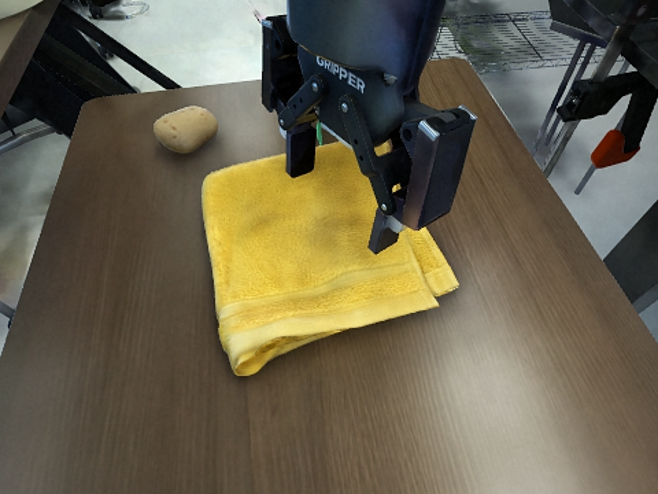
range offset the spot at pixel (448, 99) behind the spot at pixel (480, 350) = 6.5 inches
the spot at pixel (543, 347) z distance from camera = 10.1 inches
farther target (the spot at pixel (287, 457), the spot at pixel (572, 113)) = the spot at pixel (572, 113)
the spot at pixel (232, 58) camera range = 73.6 inches
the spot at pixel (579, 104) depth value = 16.2 inches
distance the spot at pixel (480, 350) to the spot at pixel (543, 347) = 1.8 inches
